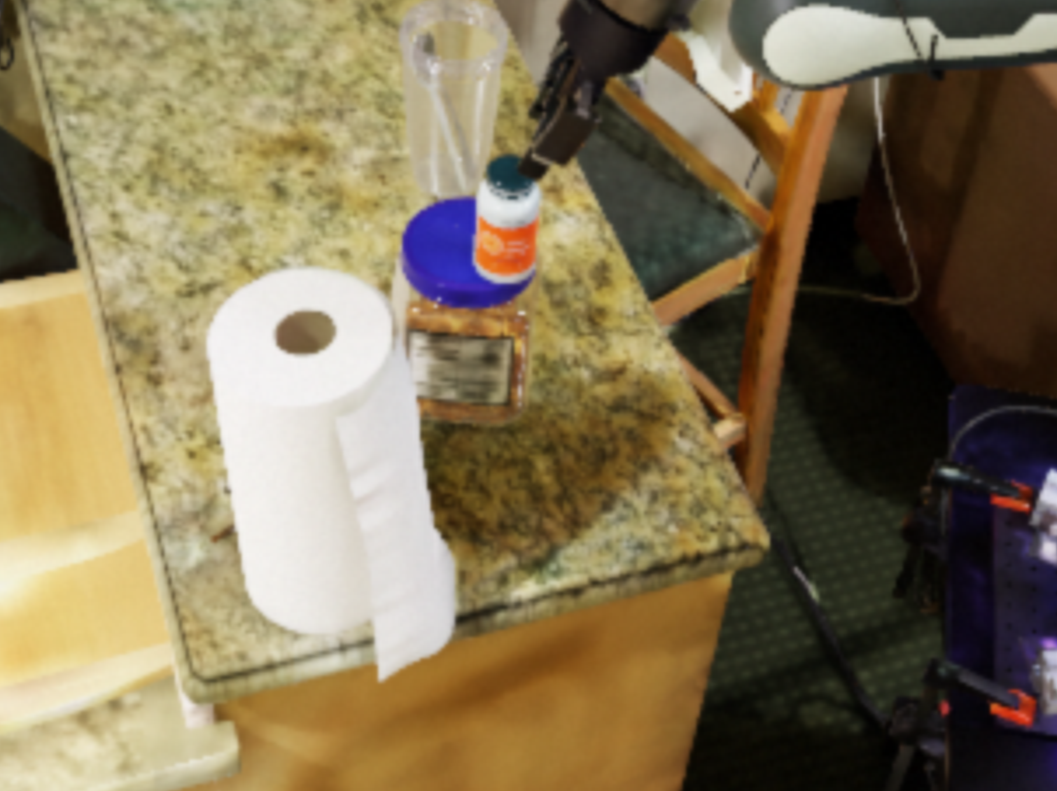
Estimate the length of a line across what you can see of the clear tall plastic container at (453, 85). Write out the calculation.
True size ≈ 8.5 cm
Edges: (406, 98), (496, 98)
Size in the image = 496 - 406 = 90 px
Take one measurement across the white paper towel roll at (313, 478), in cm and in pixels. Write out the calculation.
True size ≈ 14.6 cm
Edges: (231, 497), (423, 454)
Size in the image = sqrt((423 - 231)^2 + (497 - 454)^2) = 197 px
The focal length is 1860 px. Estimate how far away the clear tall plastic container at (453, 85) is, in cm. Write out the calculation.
Distance from the camera = focal length * true size / size in the image = 1860 * 8.5 / 90 = 175.7 cm
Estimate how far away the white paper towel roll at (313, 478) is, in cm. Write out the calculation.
Distance from the camera = focal length * true size / size in the image = 1860 * 14.6 / 197 = 137.8 cm
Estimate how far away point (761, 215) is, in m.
2.417
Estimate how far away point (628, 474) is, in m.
1.626
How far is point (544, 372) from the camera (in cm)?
169.9
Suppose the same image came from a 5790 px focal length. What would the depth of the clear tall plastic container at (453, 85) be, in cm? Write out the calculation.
Distance from the camera = focal length * true size / size in the image = 5790 * 8.5 / 90 = 546.8 cm
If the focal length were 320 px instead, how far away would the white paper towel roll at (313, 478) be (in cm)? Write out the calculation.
Distance from the camera = focal length * true size / size in the image = 320 * 14.6 / 197 = 23.7 cm
